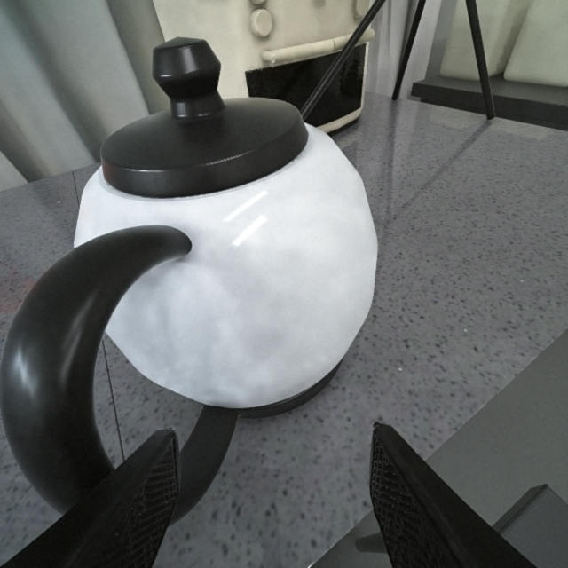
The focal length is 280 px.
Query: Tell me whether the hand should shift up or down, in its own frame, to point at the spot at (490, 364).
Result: To aim directly at the spot at (490, 364), the end effector must shift, in its own frame, down.
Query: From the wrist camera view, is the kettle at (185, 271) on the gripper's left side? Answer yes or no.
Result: Yes
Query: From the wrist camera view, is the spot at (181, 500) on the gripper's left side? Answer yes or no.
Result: Yes
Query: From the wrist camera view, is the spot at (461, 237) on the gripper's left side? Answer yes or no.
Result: No
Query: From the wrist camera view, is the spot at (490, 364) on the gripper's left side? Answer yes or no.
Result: No
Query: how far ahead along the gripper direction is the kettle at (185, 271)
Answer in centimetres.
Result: I'd say 2.7 cm.
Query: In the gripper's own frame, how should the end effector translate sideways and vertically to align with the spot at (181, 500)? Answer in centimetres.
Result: You'd move 3.3 cm to the left and 2.8 cm down.
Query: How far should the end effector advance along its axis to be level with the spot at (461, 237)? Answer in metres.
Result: Roughly 0.236 m.
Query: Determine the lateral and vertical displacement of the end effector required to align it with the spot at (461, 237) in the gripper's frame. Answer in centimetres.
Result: In the tool frame, pointing the fingers straight at the spot at (461, 237) calls for a shift of 19.4 cm to the right and 4.6 cm up.
